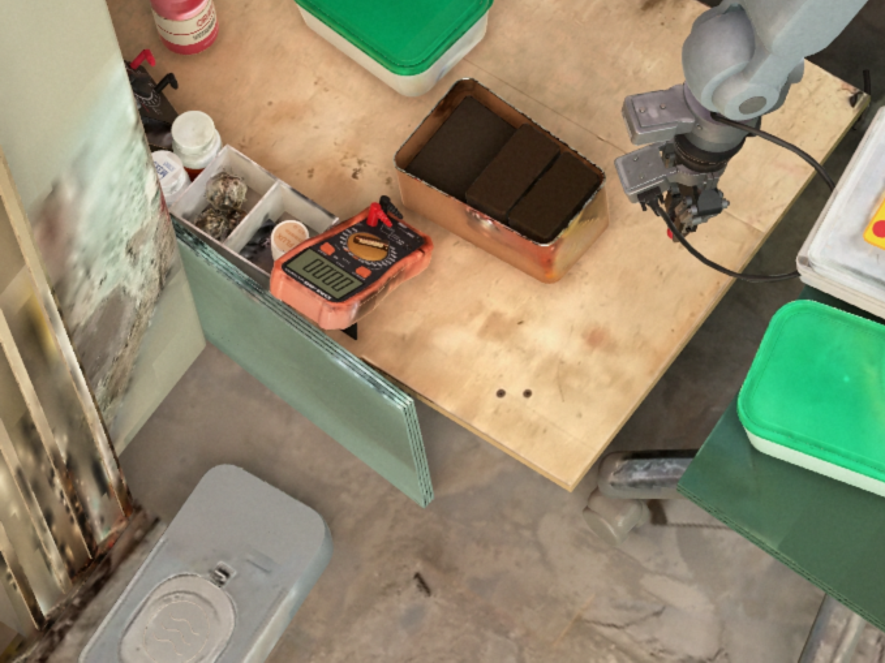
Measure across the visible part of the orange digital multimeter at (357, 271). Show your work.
Real size ≈ 9.0 cm
Opposite edges: (319, 234), (384, 298)
Size in the image = √((384 - 319)² + (298 - 234)²) = 91 px
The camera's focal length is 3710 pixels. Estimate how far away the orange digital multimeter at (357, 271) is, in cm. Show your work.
Distance from the camera = focal length · real size / size in the image = 3710 · 9.0 / 91 = 366.9 cm
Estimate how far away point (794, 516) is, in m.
3.270
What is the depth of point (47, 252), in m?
3.384
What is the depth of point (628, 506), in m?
3.645
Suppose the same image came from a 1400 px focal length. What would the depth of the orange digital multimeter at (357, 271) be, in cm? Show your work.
Distance from the camera = focal length · real size / size in the image = 1400 · 9.0 / 91 = 138.5 cm
